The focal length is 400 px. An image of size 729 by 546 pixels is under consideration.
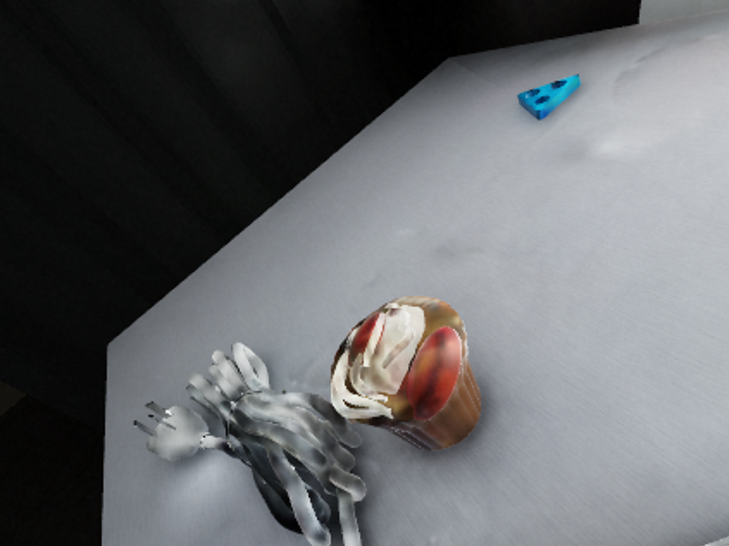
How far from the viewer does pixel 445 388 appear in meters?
0.142

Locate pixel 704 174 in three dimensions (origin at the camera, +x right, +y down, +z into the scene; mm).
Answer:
(188, -53, 217)

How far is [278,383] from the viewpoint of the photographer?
0.279 m

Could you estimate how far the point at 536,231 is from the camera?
0.830ft

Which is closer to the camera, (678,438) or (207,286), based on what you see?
(678,438)

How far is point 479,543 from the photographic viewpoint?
14.6 centimetres

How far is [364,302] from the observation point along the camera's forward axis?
0.294 m

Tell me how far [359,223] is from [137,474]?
27.1 centimetres

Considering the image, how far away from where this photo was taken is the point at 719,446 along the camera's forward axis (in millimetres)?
129

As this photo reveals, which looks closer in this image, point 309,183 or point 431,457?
point 431,457

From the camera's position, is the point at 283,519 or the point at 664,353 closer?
the point at 664,353

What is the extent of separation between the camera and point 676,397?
0.482 ft

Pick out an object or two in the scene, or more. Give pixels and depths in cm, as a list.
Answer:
- blue triangle block [538,102]: 35.9 cm
- cupcake [378,364]: 16.0 cm

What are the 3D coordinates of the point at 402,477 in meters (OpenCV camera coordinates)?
(0.018, 0.098, 0.182)

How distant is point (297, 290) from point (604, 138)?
26.6cm

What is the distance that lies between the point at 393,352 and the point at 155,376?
1.029 feet

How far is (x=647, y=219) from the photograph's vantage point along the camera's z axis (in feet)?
0.705

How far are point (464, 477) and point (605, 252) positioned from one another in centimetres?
14.2
